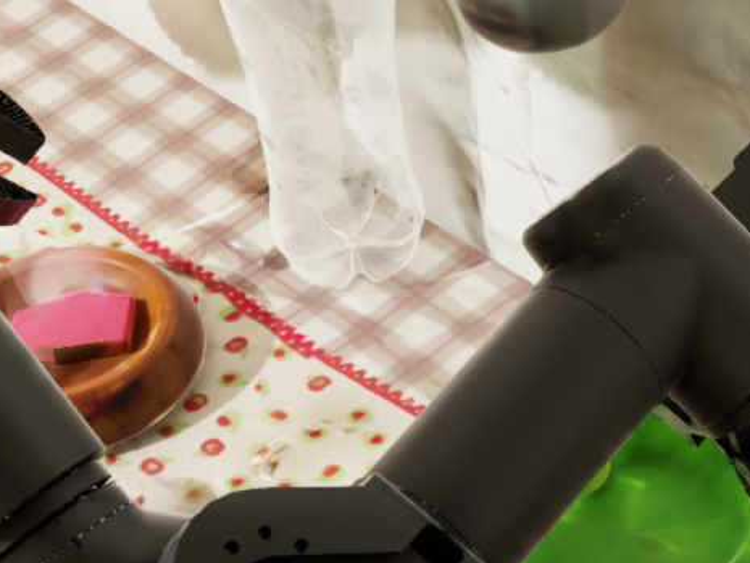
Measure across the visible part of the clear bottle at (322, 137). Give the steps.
Real size: about 9.4 cm
Opposite edges: (262, 147), (402, 126)
Apparent size = sqrt((402 - 262)^2 + (147 - 126)^2) = 142 px
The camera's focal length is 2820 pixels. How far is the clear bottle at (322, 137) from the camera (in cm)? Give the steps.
Distance from the camera = focal length * real size / apparent size = 2820 * 9.4 / 142 = 186.7 cm
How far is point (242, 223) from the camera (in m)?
2.019
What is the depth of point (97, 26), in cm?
220.4
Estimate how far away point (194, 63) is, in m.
2.131
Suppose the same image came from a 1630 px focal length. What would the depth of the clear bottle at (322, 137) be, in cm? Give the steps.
Distance from the camera = focal length * real size / apparent size = 1630 * 9.4 / 142 = 107.9 cm
